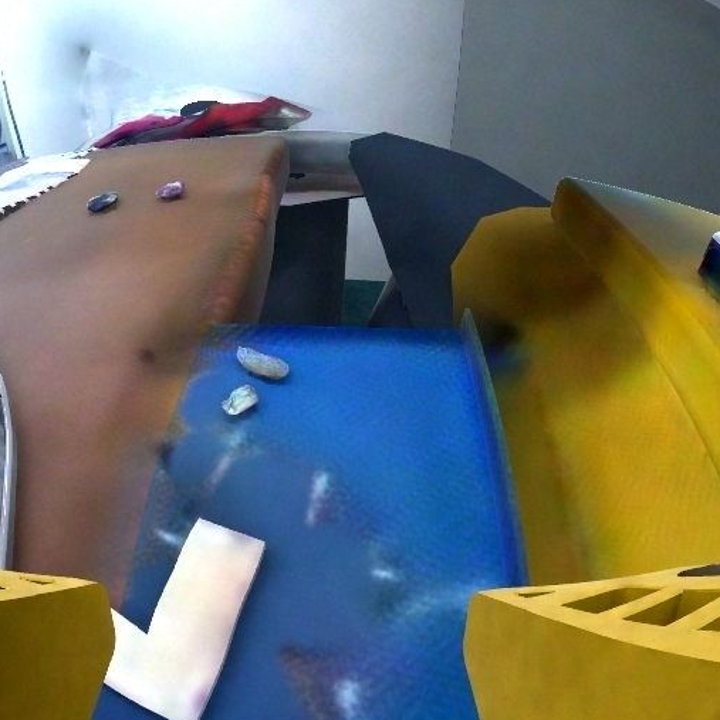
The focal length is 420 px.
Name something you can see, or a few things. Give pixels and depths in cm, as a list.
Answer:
- white block [213,571]: 13.2 cm

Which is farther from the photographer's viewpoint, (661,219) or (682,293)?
(661,219)

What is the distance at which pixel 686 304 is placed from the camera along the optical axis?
0.209 meters

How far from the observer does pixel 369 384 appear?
8.35 inches

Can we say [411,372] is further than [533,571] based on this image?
Yes

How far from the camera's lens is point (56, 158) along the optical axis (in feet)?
1.499

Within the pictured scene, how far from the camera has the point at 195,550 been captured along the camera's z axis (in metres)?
0.136

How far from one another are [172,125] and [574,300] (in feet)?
2.736

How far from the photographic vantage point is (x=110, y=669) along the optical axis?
0.097 metres

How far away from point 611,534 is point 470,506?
91 millimetres

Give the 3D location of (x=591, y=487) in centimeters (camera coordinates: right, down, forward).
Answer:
(13.0, 7.2, 20.5)

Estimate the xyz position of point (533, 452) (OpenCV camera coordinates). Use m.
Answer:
(0.102, 0.054, 0.231)

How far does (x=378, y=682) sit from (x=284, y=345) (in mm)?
170

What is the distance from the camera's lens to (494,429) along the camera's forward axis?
0.179m

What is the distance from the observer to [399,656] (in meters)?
0.121

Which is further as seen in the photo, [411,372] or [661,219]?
[661,219]

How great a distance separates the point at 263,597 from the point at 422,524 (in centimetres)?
6.7

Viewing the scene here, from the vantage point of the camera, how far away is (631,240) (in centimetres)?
26.3
